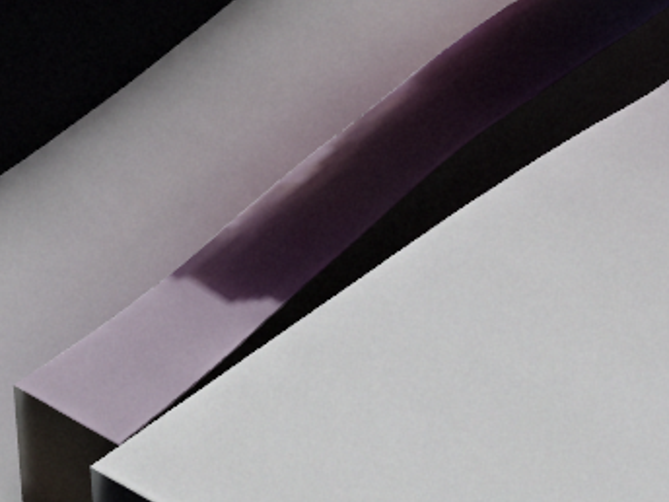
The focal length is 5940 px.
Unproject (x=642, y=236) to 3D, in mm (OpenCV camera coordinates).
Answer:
(80, -4, 1541)

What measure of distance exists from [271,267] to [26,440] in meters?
0.083

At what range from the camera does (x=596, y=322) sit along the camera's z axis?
1512 mm

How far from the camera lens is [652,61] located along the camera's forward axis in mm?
1659

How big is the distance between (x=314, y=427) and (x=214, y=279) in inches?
3.47

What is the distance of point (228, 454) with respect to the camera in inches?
57.94

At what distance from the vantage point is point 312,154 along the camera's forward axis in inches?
63.06

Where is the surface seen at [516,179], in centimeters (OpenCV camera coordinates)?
(4.8, -1.9, 156.4)

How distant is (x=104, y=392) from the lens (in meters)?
1.517

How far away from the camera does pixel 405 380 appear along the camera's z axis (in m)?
1.494

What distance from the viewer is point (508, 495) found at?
1.455m

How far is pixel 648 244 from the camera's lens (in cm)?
153.9

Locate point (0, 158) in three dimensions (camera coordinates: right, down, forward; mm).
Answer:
(-93, -26, 1662)

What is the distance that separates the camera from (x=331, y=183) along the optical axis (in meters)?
1.590
